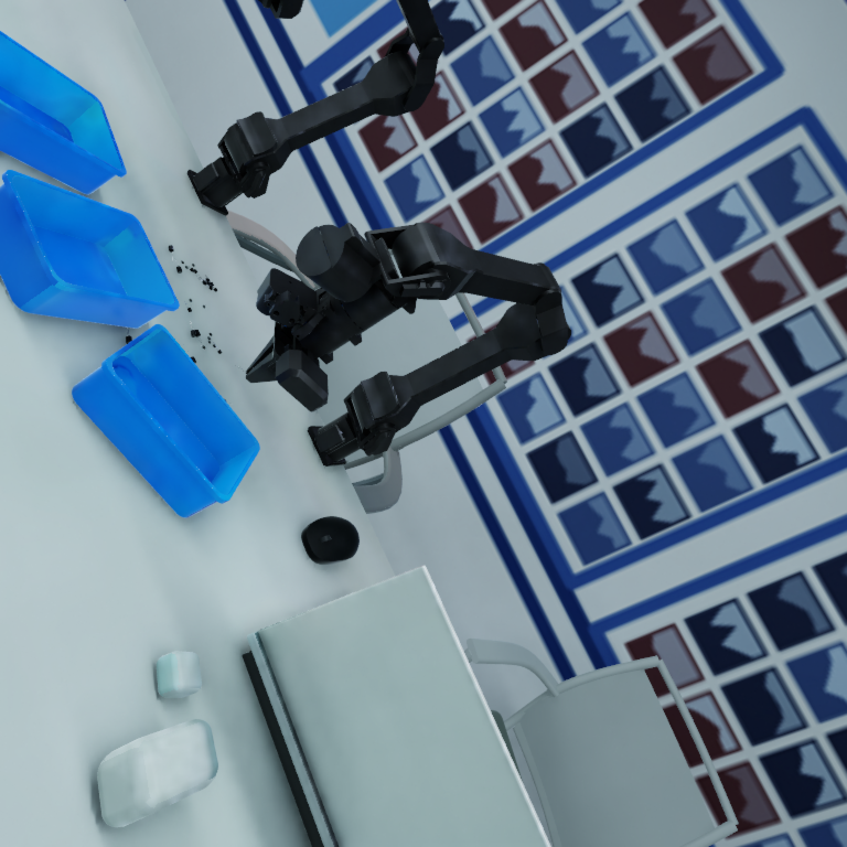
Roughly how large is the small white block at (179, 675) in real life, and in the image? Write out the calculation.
Real size ~ 3.6 cm
Opposite edges: (179, 650), (179, 698)
Size in pixels = 698 - 650 = 48 px
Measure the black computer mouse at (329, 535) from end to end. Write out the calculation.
Real size ~ 6.0 cm
Opposite edges: (323, 517), (338, 562)
Size in pixels = sqrt((338 - 323)**2 + (562 - 517)**2) = 47 px
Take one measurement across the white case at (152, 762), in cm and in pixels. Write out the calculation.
Real size ~ 4.7 cm
Opposite edges: (140, 737), (171, 803)
Size in pixels = sqrt((171 - 140)**2 + (803 - 737)**2) = 73 px
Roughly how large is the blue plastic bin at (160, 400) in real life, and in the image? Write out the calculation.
Real size ~ 19.1 cm
Opposite edges: (111, 355), (232, 494)
Size in pixels = sqrt((232 - 111)**2 + (494 - 355)**2) = 184 px
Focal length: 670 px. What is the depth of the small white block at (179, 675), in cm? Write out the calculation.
Depth = focal length * real size / size in pixels = 670 * 3.6 / 48 = 50.2 cm
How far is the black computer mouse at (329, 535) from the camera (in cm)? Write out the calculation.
Depth = focal length * real size / size in pixels = 670 * 6.0 / 47 = 85.5 cm
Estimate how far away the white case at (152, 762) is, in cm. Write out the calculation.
Depth = focal length * real size / size in pixels = 670 * 4.7 / 73 = 43.1 cm
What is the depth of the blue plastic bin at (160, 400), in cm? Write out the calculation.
Depth = focal length * real size / size in pixels = 670 * 19.1 / 184 = 69.5 cm
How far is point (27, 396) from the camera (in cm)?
56.4
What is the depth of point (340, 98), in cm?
103.1
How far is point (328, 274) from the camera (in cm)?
65.0
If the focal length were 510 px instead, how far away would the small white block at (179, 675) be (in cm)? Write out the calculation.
Depth = focal length * real size / size in pixels = 510 * 3.6 / 48 = 38.2 cm
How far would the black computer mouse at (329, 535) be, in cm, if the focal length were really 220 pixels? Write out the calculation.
Depth = focal length * real size / size in pixels = 220 * 6.0 / 47 = 28.1 cm
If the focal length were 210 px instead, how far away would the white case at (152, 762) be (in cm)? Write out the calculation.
Depth = focal length * real size / size in pixels = 210 * 4.7 / 73 = 13.5 cm
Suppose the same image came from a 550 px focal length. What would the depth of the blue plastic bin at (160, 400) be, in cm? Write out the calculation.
Depth = focal length * real size / size in pixels = 550 * 19.1 / 184 = 57.1 cm
